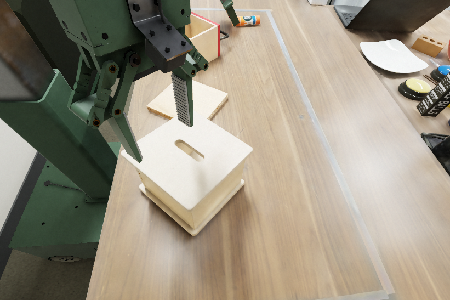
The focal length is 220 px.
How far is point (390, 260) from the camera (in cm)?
38.8
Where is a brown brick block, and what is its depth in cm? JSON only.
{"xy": [421, 43], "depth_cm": 87.0}
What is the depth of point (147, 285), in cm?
34.6
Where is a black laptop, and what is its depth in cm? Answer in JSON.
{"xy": [411, 6], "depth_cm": 82.1}
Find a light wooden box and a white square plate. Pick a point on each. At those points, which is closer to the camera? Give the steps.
Light wooden box: pixel (189, 193), depth ≈ 30.5 cm
White square plate: pixel (398, 62), depth ≈ 82.9 cm
Depths: 30.5 < 82.9
Closer to the camera: light wooden box
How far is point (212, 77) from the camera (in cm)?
64.0
